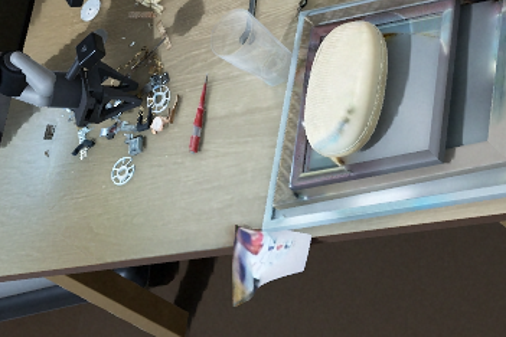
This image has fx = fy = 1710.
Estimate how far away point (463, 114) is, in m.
2.271
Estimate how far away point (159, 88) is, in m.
2.683
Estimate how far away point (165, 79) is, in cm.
267.8
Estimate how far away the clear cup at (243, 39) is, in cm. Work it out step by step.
Actual size ≈ 12.6 cm
Opposite edges: (216, 23), (289, 67)
Size in the image = √((289 - 216)² + (67 - 23)²) = 85 px
Distance = focal length × actual size / size in the image = 1710 × 12.6 / 85 = 253.5 cm
